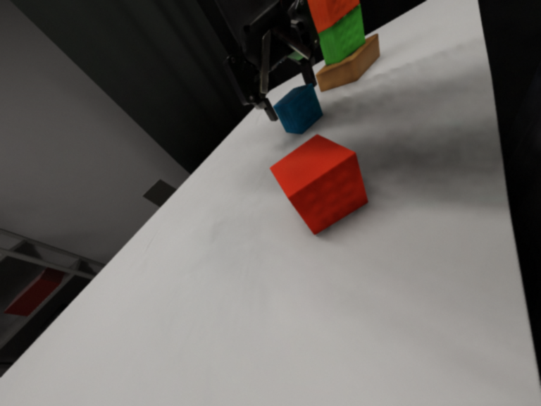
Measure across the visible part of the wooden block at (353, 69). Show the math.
Physical size ≈ 4.4 cm
Endpoints: (346, 57), (359, 78)
Size in pixels = √((359 - 346)² + (78 - 57)²) = 25 px
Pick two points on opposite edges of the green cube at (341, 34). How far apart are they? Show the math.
Physical size ≈ 5.8 cm
Endpoints: (334, 23), (354, 51)
Size in pixels = √((354 - 334)² + (51 - 23)²) = 34 px
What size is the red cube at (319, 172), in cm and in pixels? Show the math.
Physical size ≈ 7.3 cm
Endpoints: (302, 144), (346, 215)
Size in pixels = √((346 - 302)² + (215 - 144)²) = 84 px
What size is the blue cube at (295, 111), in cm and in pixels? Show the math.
Physical size ≈ 7.3 cm
Endpoints: (280, 120), (318, 100)
Size in pixels = √((318 - 280)² + (120 - 100)²) = 43 px
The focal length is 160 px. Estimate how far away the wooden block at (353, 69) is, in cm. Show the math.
Distance = focal length × physical size / size in pixels = 160 × 4.4 / 25 = 28.2 cm
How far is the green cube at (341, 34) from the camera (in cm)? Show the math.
Distance = focal length × physical size / size in pixels = 160 × 5.8 / 34 = 27.3 cm
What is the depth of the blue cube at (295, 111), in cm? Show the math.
Distance = focal length × physical size / size in pixels = 160 × 7.3 / 43 = 27.2 cm
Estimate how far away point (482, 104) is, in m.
0.139
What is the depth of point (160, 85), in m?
0.712
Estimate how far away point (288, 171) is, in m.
0.132
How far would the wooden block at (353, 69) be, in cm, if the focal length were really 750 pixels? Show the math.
Distance = focal length × physical size / size in pixels = 750 × 4.4 / 25 = 132.0 cm
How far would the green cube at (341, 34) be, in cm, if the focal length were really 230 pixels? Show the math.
Distance = focal length × physical size / size in pixels = 230 × 5.8 / 34 = 39.2 cm
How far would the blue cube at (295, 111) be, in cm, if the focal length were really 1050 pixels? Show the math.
Distance = focal length × physical size / size in pixels = 1050 × 7.3 / 43 = 178.3 cm
